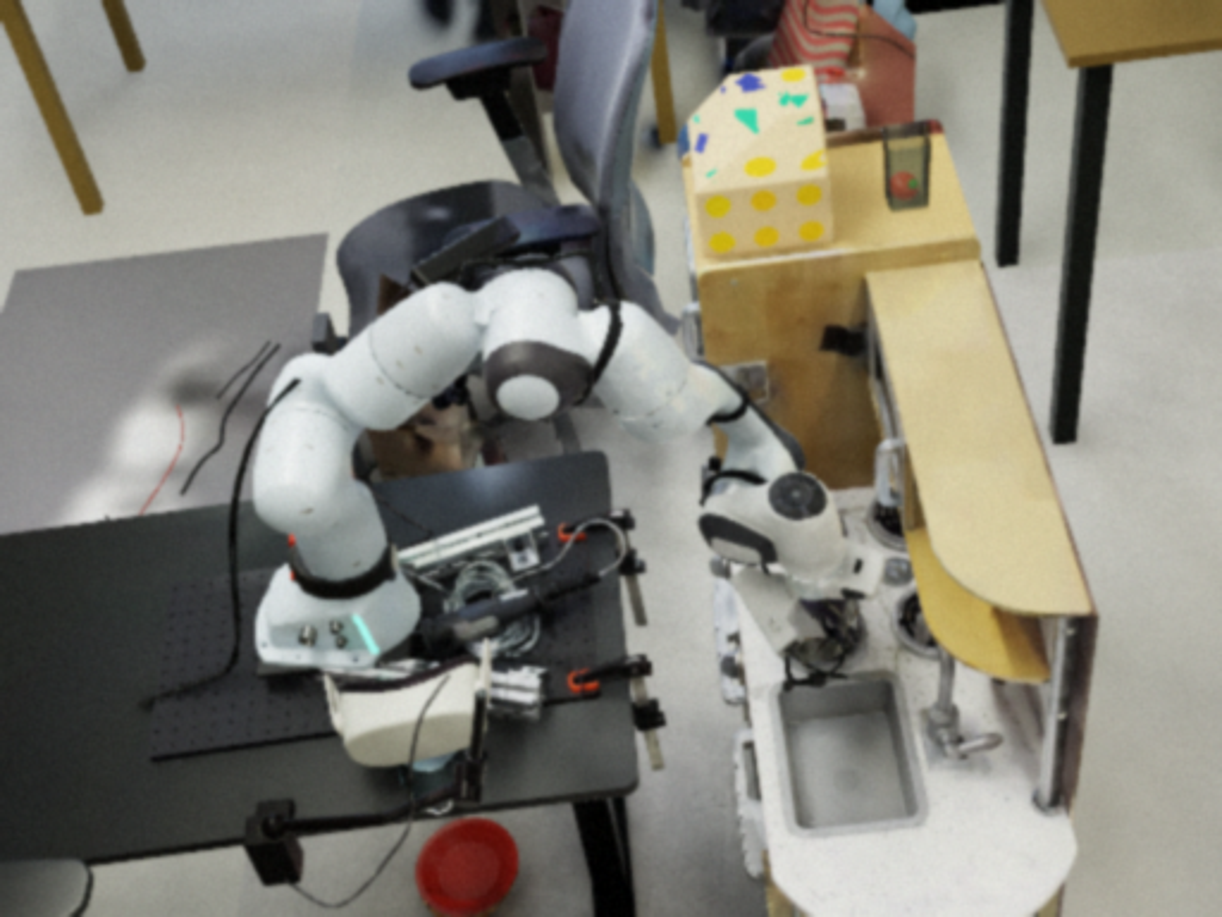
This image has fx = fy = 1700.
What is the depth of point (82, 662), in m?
2.364
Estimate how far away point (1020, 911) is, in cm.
207.9
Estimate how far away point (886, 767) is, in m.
2.324
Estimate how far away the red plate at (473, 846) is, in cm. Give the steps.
Physical span ≈ 17.6 cm
Edges: (415, 866), (517, 866)
Span in pixels = 517 − 415 = 102 px
Depth = focal length × physical span / span in pixels = 1700 × 17.6 / 102 = 293.3 cm
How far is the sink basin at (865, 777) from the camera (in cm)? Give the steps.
Physical span ≈ 18.7 cm
Edges: (776, 764), (916, 745)
Span in pixels = √((916 − 776)² + (764 − 745)²) = 141 px
Depth = focal length × physical span / span in pixels = 1700 × 18.7 / 141 = 225.5 cm
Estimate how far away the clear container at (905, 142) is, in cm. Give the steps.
Physical span ≈ 11.8 cm
Edges: (906, 122), (906, 209)
Span in pixels = 209 − 122 = 87 px
Depth = focal length × physical span / span in pixels = 1700 × 11.8 / 87 = 230.6 cm
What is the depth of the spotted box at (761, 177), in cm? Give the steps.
Physical span ≈ 24.5 cm
Edges: (748, 71), (770, 250)
Span in pixels = √((770 − 748)² + (250 − 71)²) = 180 px
Depth = focal length × physical span / span in pixels = 1700 × 24.5 / 180 = 231.4 cm
